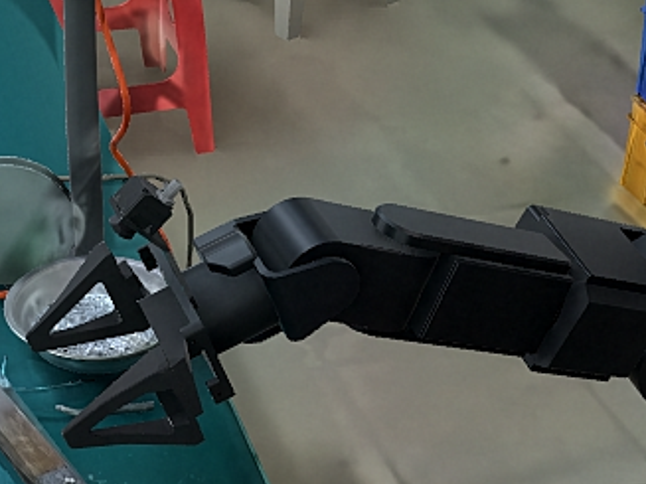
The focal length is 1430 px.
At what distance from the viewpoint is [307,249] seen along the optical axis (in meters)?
0.866

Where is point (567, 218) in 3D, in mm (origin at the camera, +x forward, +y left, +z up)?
(1028, -176, 17)

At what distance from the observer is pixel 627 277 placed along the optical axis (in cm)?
98.6

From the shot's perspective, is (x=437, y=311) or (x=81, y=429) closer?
(x=81, y=429)

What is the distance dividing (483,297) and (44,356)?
0.332 meters

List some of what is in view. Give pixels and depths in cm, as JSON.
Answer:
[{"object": "long rectangular bar", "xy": [8, 419], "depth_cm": 97.8}]

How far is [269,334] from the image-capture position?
0.905m

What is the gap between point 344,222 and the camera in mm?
903

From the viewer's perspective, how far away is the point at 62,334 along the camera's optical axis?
927 mm

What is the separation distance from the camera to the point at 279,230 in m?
0.891

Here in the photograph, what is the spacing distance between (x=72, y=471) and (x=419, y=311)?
0.824 feet

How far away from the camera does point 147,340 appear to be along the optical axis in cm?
107.7

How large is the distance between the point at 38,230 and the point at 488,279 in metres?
0.375

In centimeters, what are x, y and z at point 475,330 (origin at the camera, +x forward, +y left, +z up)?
(95.4, -10.1, -5.9)

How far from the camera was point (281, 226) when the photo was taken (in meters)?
0.893

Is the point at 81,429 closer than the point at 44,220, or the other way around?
the point at 81,429

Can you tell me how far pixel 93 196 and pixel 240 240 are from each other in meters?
0.254

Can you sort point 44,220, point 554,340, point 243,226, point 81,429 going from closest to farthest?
point 81,429
point 243,226
point 554,340
point 44,220
